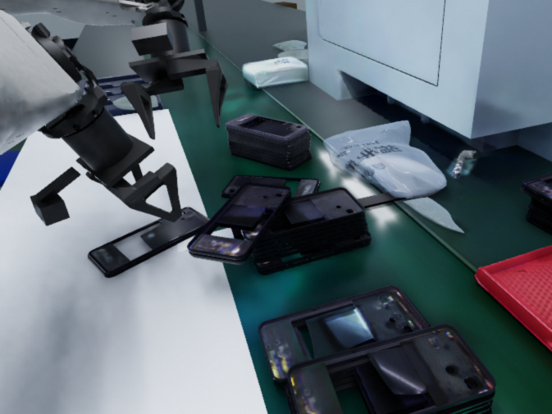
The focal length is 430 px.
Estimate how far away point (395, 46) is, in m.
0.80
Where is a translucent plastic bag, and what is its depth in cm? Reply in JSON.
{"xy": [369, 162], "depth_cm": 69.3}
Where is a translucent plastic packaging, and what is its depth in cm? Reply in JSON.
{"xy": [419, 204], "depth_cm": 63.6}
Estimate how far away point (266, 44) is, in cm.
188.7
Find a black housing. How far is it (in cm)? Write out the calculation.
Position in the image: (175, 231)
Edge pixels: (95, 266), (205, 216)
Size in the image = √((205 - 95)² + (266 - 216)²) = 121 px
Real size ≈ 15.9 cm
Distance = focal length × real size / size in the image = 430 × 15.9 / 121 = 56.5 cm
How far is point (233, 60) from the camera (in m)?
1.63
